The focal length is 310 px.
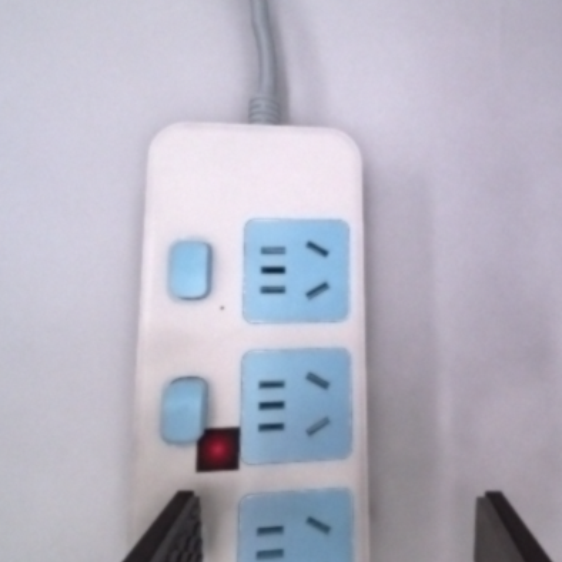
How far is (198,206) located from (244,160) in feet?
0.07

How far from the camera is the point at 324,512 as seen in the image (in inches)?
3.67

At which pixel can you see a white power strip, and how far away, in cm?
(273,260), 10.1 cm

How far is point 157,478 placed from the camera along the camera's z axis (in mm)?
101

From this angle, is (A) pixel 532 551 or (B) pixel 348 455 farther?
(B) pixel 348 455

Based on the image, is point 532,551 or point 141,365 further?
point 141,365

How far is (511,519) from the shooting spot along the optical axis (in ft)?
0.22

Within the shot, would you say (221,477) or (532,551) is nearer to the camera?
(532,551)

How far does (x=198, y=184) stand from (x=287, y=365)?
0.211 ft

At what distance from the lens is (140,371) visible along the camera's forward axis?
0.10 meters

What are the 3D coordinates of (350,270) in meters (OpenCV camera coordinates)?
(0.024, -0.005, 0.097)

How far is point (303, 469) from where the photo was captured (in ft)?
0.31

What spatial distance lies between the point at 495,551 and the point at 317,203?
0.343 feet

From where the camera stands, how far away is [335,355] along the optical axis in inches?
3.78

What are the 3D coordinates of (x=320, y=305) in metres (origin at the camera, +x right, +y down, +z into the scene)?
(0.014, 0.007, 0.098)

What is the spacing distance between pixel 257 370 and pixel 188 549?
0.148 feet

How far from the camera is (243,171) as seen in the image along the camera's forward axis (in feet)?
0.34

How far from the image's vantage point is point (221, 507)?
0.321 ft
